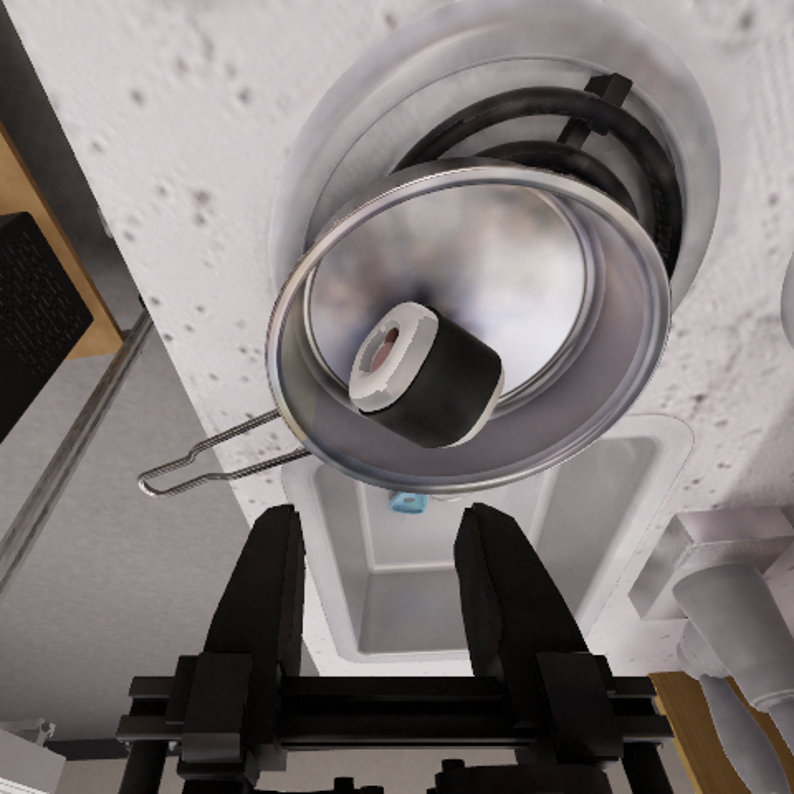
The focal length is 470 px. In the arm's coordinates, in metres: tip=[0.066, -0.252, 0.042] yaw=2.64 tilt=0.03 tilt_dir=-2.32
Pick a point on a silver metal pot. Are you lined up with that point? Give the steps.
Silver metal pot: pixel (449, 219)
Going straight down, the gripper lands at: (372, 397)
Offset right in the picture ≈ 0.017 m
Offset up in the picture ≈ 0.060 m
Picture right, in the arm's axes = (cos(yaw), sin(yaw)) = (cos(2.64), sin(2.64)) = (-0.877, 0.481)
Picture up, in the arm's axes = (-sin(yaw), cos(yaw)) = (-0.481, -0.877)
Move = offset right * picture right + offset up * picture up = 0.017 * (-0.877, 0.481) + 0.060 * (-0.481, -0.877) = (-0.044, -0.044) m
Goal = tip + move = (0.066, -0.252) + (-0.044, -0.044) = (0.022, -0.296) m
Length of the move = sqrt((-0.044)^2 + (-0.044)^2) = 0.062 m
Lined up (within 0.02 m)? 0.062 >= 0.02, so no
